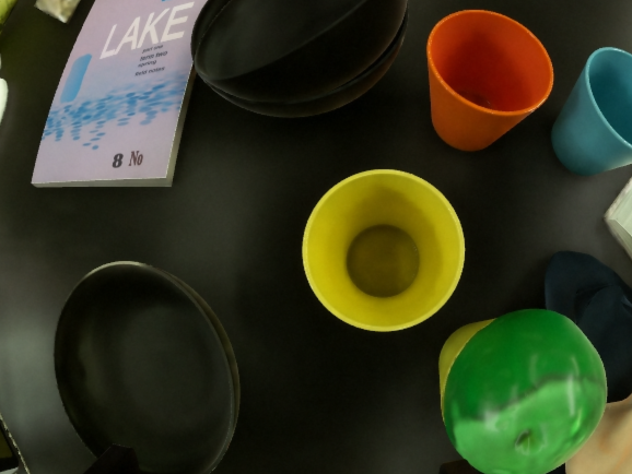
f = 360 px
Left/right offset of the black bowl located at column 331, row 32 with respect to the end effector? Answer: 0.016 m to the right, approximately.
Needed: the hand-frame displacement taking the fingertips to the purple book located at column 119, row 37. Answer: Move the gripper 0.220 m to the left, 0.300 m up and 0.220 m forward.
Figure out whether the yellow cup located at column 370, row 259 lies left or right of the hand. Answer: The answer is right.
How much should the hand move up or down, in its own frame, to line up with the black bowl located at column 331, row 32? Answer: The up/down offset of the black bowl located at column 331, row 32 from the tool axis, in gripper coordinates, is 0.175 m up.
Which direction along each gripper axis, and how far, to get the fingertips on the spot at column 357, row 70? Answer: The fingertips will meet the spot at column 357, row 70 after a gripper-frame move of 0.032 m to the right, 0.171 m up and 0.101 m forward.
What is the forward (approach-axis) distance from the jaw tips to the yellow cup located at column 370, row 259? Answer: 0.151 m along the approach axis.
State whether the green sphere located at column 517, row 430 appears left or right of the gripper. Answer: Right, I think.
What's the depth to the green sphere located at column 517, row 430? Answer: Somewhere near 0.102 m.
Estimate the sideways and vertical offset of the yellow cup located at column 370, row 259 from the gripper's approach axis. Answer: Aligning the claw with the yellow cup located at column 370, row 259 in gripper coordinates takes 0.044 m to the right and 0.057 m up.
